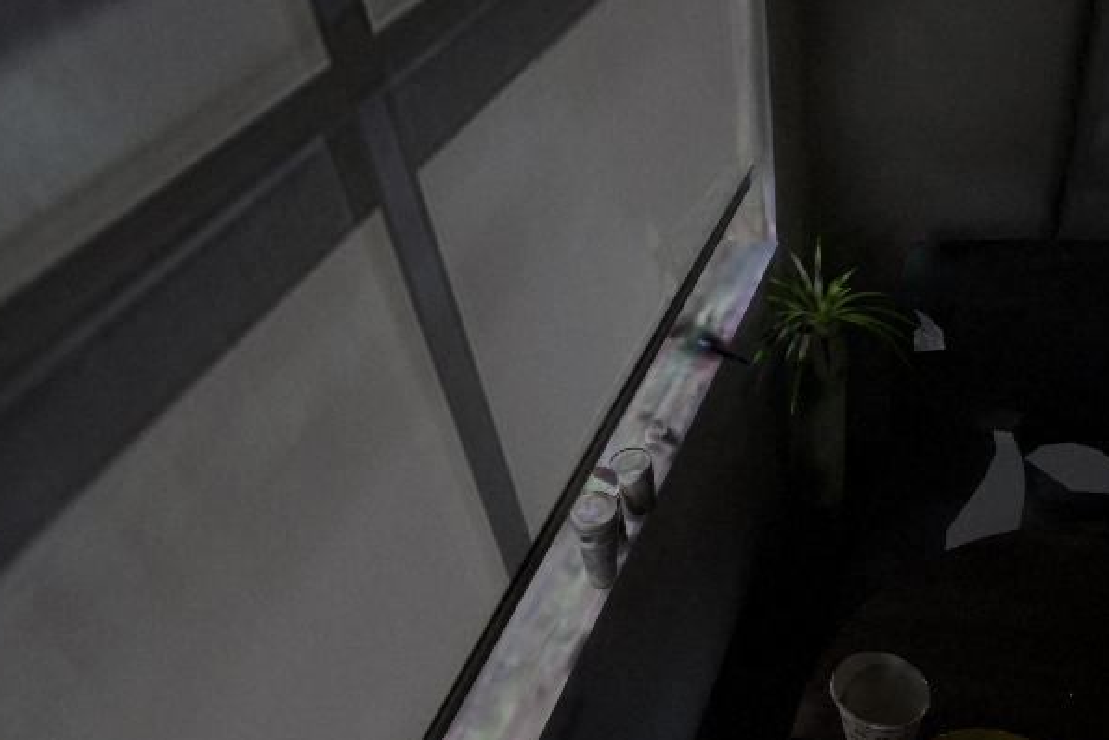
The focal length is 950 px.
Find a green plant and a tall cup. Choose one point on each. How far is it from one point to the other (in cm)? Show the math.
Green plant: pixel (818, 378), depth: about 223.0 cm
Tall cup: pixel (888, 714), depth: about 101.3 cm
Difference across the image: about 53.4 cm
Depth difference = 223.0 - 101.3 = 121.7 cm
Total distance = sqrt(difference across the image^2 + depth difference^2) = sqrt(53.4^2 + 121.7^2) = 132.9 cm
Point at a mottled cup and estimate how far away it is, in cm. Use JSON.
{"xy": [591, 538], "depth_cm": 141.8}
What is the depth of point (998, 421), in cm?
230.5
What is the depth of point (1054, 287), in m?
2.089
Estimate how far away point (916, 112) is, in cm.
222.4
